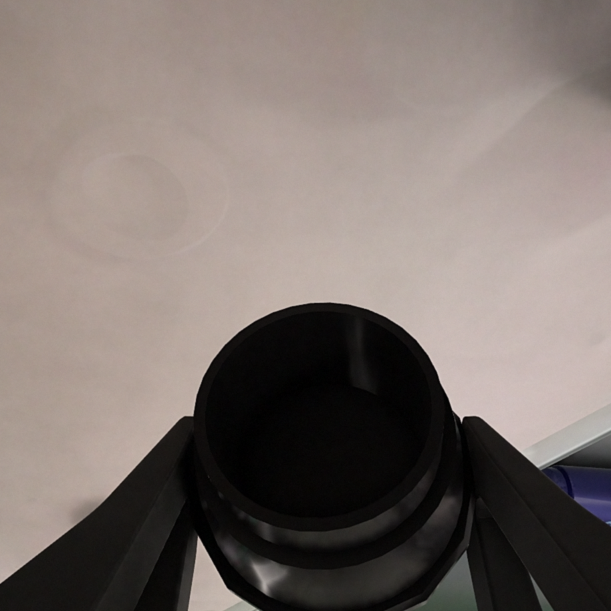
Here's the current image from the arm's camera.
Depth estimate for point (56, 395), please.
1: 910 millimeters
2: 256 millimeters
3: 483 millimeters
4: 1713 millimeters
2
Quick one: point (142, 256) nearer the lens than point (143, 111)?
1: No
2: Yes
1
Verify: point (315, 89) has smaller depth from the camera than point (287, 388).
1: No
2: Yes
1
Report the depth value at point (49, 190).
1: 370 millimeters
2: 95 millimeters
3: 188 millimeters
3
